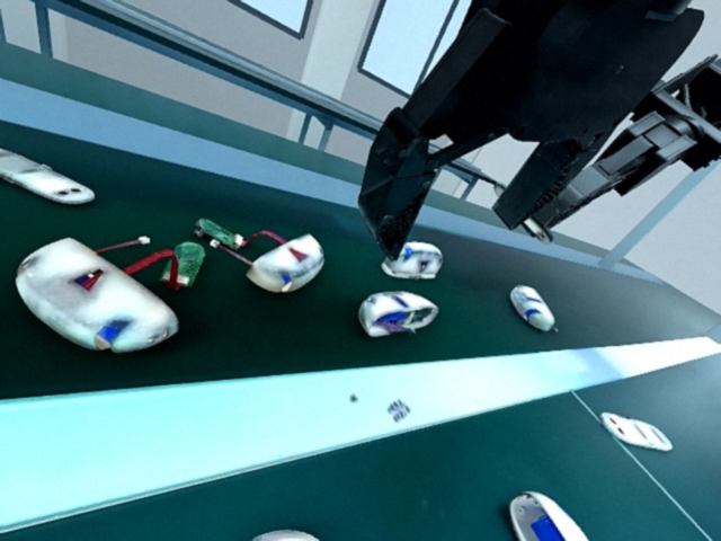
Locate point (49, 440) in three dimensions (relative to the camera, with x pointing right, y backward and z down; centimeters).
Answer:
(-14.0, -13.0, 7.6)

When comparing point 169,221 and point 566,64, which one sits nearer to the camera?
point 566,64

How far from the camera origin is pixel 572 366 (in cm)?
38.9

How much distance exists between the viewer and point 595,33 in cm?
9.3

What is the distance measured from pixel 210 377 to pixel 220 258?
0.125 metres

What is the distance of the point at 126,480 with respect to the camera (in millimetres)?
130

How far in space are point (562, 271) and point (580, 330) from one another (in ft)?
1.247

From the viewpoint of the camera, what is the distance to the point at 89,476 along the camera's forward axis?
0.126m

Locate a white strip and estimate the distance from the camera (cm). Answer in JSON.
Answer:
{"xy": [223, 428], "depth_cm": 16.2}

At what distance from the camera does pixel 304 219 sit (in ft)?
1.341

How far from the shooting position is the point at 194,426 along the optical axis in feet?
0.514

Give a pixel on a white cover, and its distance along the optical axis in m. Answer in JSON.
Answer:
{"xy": [641, 428], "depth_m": 0.328}

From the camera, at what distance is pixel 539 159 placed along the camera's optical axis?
0.199 meters

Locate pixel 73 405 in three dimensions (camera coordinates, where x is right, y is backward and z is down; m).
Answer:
(-0.142, -0.143, 0.066)

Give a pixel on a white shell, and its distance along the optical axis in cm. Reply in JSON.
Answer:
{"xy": [376, 307], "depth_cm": 26.4}

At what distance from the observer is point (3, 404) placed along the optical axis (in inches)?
5.24

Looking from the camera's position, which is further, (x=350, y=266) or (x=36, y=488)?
(x=350, y=266)

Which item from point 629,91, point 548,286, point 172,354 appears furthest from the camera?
point 548,286

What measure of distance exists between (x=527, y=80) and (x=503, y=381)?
0.282 m

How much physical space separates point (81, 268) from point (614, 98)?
0.942 feet
